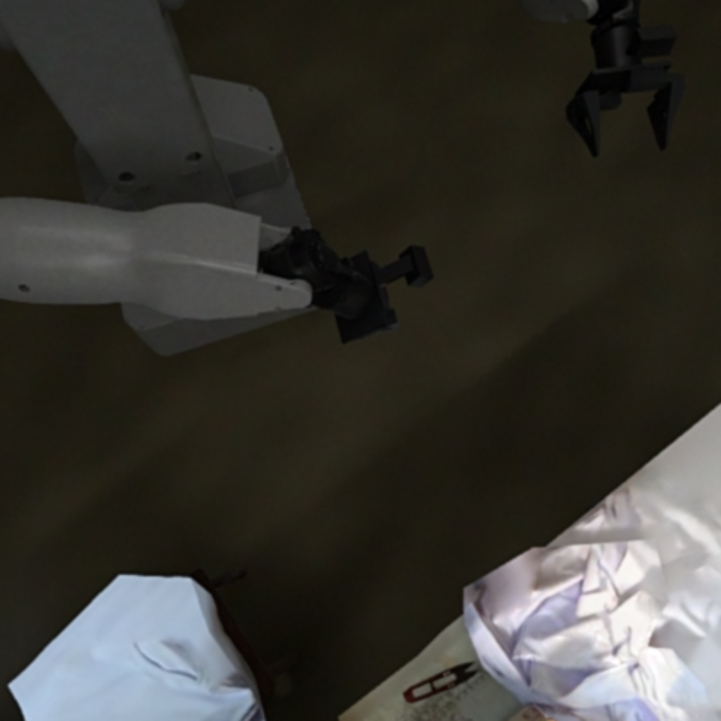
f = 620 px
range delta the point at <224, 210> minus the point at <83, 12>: -122mm
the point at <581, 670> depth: 757mm
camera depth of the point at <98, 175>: 1457mm
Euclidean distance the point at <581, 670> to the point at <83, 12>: 1022mm
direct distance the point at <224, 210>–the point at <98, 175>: 967mm
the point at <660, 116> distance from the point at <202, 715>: 1079mm
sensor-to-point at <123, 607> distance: 949mm
